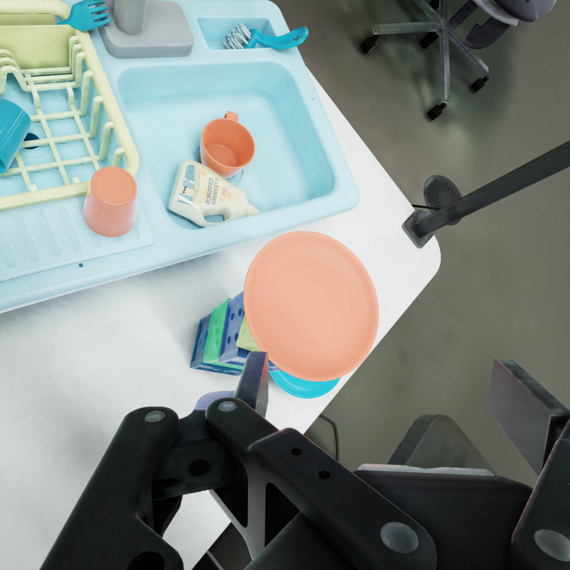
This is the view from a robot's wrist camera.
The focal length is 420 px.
Q: Which is further into the scene, the orange container seen at x=228, y=151 or the dark blue block seen at x=198, y=364?
A: The orange container
Q: In three-dimensional space, how far apart are the dark blue block seen at x=198, y=364 and the orange plate seen at x=285, y=283?
A: 182 mm
Q: What depth would a depth sensor at the camera report for the light yellow green drying rack seen at x=22, y=32?
A: 351 mm
Q: Please estimate how far the chair seen at x=526, y=8 lies from the blue toy brush seen at x=265, y=40.
A: 1490 mm
